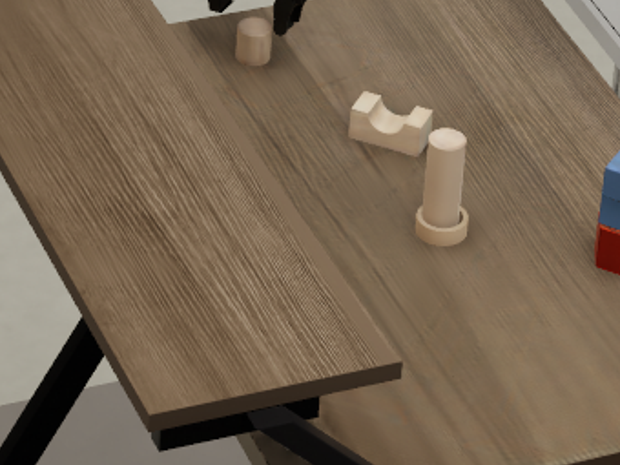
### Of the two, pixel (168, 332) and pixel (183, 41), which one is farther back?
Pixel (183, 41)

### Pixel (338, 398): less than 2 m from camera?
No

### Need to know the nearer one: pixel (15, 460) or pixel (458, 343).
Pixel (458, 343)

